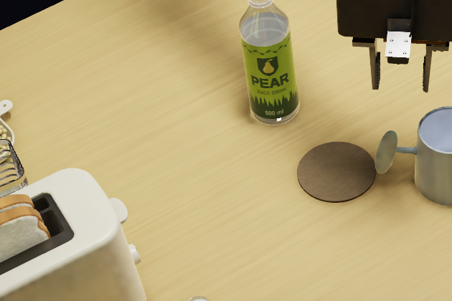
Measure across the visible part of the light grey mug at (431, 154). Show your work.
True size ≈ 11.5 cm
Endpoints: (431, 110), (431, 201)
Size in pixels = 201 − 110 = 91 px
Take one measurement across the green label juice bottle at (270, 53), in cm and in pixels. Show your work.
True size ≈ 6.4 cm
Endpoints: (243, 57), (292, 50)
Size in pixels = √((292 − 243)² + (57 − 50)²) = 49 px
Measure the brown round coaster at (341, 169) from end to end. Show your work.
True size ≈ 10.1 cm
Endpoints: (297, 172), (375, 172)
Size in pixels = 375 − 297 = 78 px
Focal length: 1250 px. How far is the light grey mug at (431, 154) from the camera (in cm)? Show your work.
Distance from the camera = focal length × true size / size in pixels = 1250 × 11.5 / 91 = 158.0 cm
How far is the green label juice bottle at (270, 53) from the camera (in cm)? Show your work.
Distance from the camera = focal length × true size / size in pixels = 1250 × 6.4 / 49 = 163.3 cm
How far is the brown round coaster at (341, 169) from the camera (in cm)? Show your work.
Distance from the camera = focal length × true size / size in pixels = 1250 × 10.1 / 78 = 161.9 cm
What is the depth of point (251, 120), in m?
1.696
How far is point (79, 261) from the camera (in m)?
1.360
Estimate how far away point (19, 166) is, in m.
1.573
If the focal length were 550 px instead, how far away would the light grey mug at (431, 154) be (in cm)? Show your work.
Distance from the camera = focal length × true size / size in pixels = 550 × 11.5 / 91 = 69.5 cm
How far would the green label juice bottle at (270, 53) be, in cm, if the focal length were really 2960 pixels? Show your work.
Distance from the camera = focal length × true size / size in pixels = 2960 × 6.4 / 49 = 386.6 cm
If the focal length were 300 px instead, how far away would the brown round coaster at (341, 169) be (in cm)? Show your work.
Distance from the camera = focal length × true size / size in pixels = 300 × 10.1 / 78 = 38.8 cm
